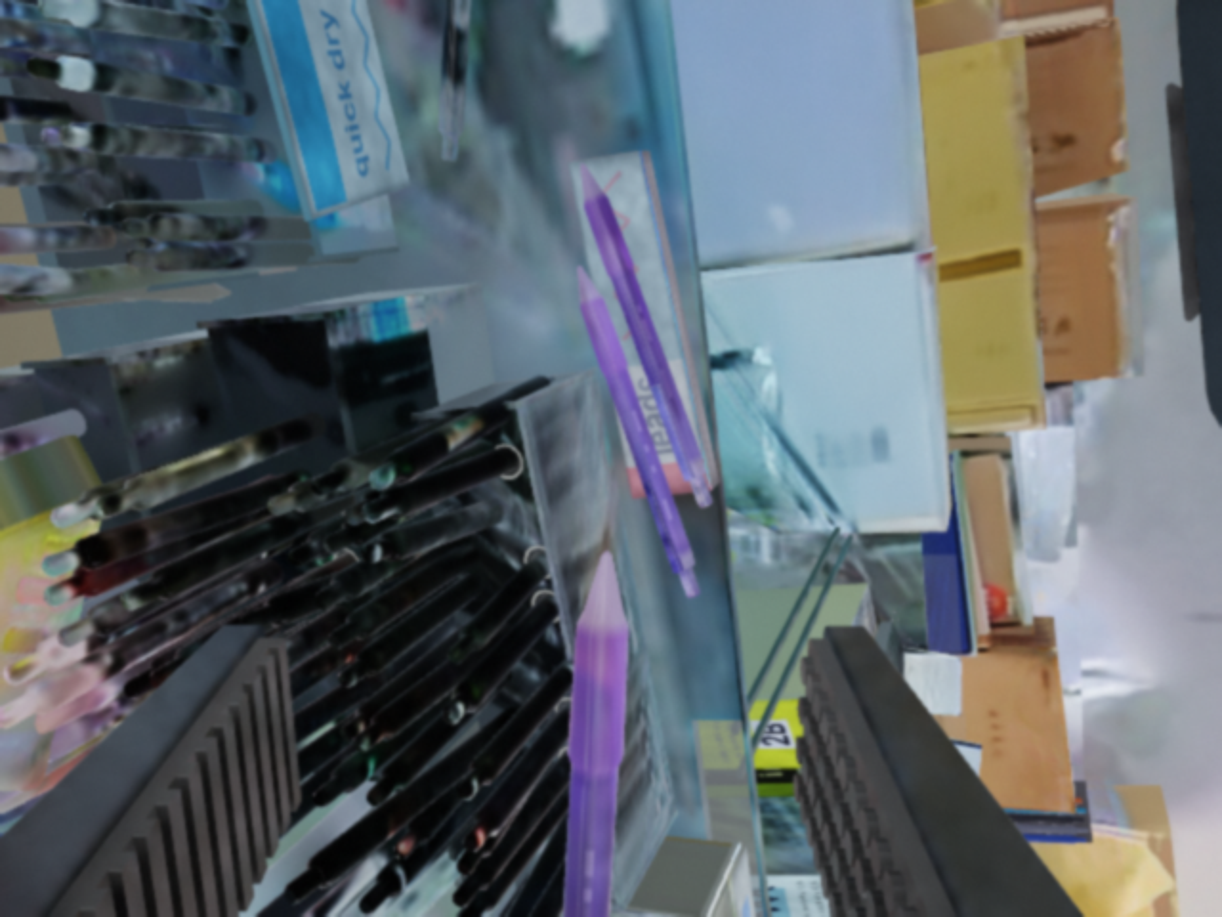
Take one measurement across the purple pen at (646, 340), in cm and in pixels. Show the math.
True size ≈ 14.6 cm
Edges: (580, 162), (708, 505)
Size in the image = √((708 - 580)² + (505 - 162)²) = 366 px
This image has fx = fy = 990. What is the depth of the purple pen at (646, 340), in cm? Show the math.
Depth = focal length · true size / size in the image = 990 · 14.6 / 366 = 39.5 cm
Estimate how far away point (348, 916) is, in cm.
34.6
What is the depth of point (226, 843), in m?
0.097
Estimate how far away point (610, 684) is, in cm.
19.3
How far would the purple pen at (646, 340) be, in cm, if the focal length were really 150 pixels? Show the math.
Depth = focal length · true size / size in the image = 150 · 14.6 / 366 = 6.0 cm
